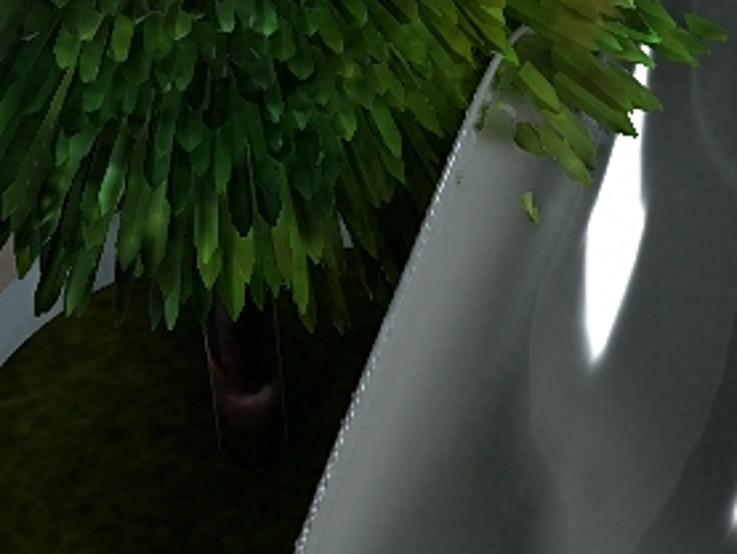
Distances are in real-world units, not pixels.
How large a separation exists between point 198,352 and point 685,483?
0.296ft

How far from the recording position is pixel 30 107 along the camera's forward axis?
0.167m

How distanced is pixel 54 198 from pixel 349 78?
30 mm

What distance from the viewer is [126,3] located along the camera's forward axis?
0.164 meters

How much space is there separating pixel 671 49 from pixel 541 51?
0.54 inches

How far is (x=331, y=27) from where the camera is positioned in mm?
168

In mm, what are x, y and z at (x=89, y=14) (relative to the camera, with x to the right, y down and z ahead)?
(-25, -24, 164)

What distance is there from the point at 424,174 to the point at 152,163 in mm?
28

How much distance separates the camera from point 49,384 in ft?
0.894

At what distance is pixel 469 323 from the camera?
0.189m

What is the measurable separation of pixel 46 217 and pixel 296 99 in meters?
0.026

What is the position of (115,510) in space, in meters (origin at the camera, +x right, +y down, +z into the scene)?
(-0.036, 0.033, 0.254)

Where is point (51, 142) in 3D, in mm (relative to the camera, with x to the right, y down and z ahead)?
(-30, -13, 172)

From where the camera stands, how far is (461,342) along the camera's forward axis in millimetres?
189

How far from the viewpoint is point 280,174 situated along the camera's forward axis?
0.191 m

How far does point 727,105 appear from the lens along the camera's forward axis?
189 mm

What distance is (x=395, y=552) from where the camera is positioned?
0.202 metres
